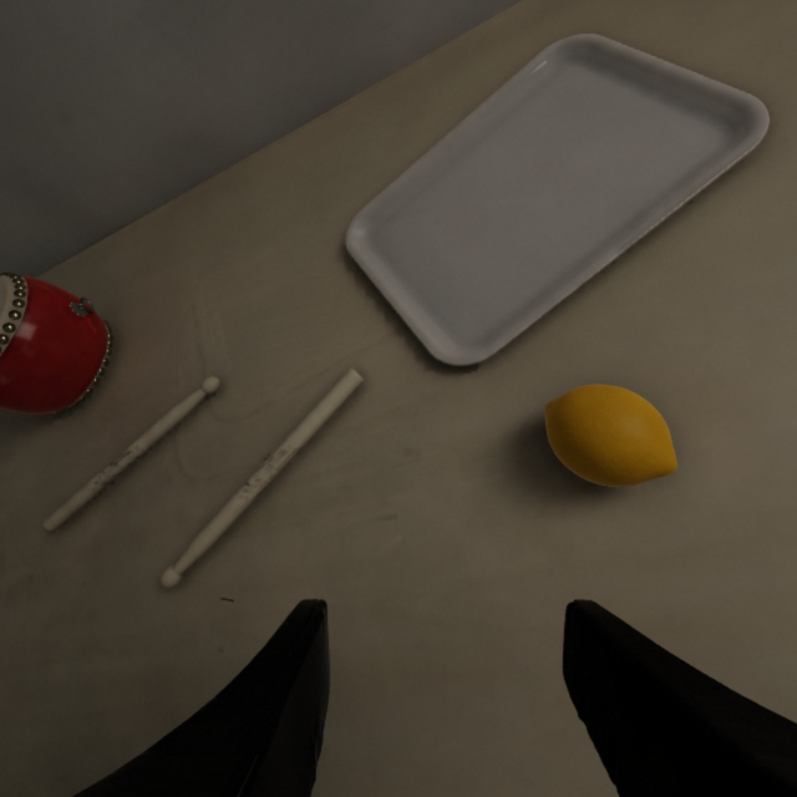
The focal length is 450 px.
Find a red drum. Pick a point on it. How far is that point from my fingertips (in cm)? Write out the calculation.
Where the fingertips would meet: at (445, 637), depth ≈ 10.7 cm
Red drum: at (18, 328), depth ≈ 41.5 cm
Forward = object depth − fingertip depth = 41.5 − 10.7 = 30.8 cm
Right of the fingertips ≈ -35.9 cm
Down from the fingertips ≈ -12.3 cm
Straight-line distance = √(forward² + right² + down²) = √(30.8² + (-35.9)² + (-12.3)²) = 48.9 cm
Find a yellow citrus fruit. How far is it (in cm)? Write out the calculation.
Pixel: (590, 416)
Edge pixels: (596, 385), (621, 486)
Apparent size = √((621 − 596)² + (486 − 385)²) = 104 px
True size ≈ 5.3 cm
Distance = focal length × true size ÷ apparent size = 450 × 5.3 ÷ 104 = 22.9 cm
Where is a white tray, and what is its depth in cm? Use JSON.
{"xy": [597, 155], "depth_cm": 32.7}
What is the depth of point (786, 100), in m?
0.29
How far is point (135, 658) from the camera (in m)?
0.35
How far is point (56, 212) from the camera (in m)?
0.56
